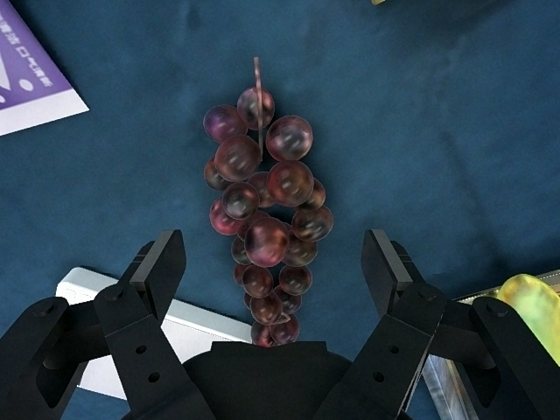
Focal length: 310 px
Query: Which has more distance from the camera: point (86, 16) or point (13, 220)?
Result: point (13, 220)
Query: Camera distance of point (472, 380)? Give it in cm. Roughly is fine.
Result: 9
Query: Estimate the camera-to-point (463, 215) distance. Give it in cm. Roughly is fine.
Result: 17
